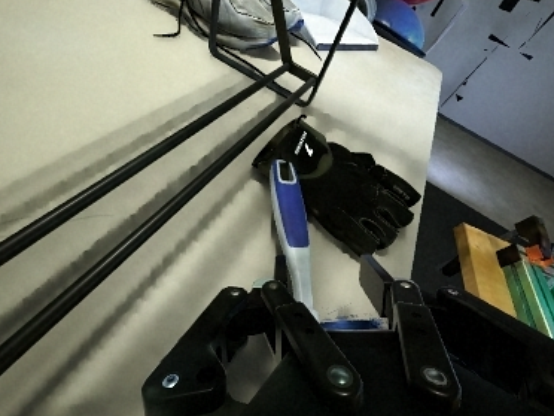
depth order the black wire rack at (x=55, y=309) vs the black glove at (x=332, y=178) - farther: black glove
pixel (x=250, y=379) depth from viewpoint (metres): 0.153
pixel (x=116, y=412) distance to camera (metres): 0.126
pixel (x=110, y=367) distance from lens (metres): 0.136
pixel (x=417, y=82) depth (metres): 0.589
